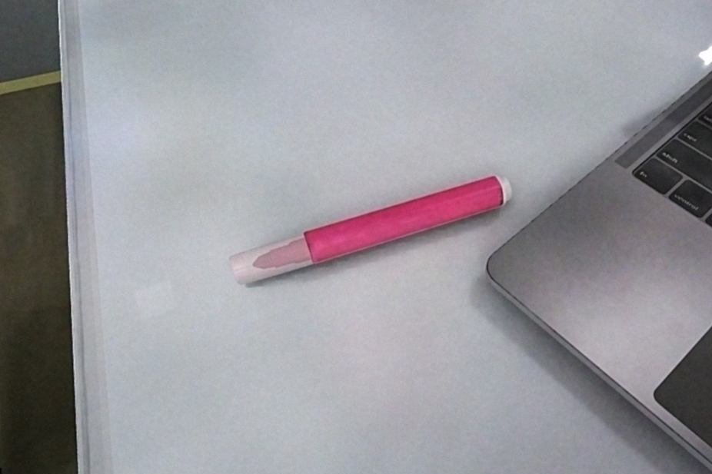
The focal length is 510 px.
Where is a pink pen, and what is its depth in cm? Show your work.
Pixel: (454, 206)
Endpoints: (308, 248), (510, 186)
Span in pixels = sqrt((510 - 308)^2 + (248 - 186)^2) = 211 px
True span: about 9.5 cm
Depth = focal length * true span / span in pixels = 510 * 9.5 / 211 = 23.0 cm
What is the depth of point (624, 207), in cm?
22.6
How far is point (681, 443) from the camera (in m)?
0.18
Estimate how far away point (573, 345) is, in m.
0.20
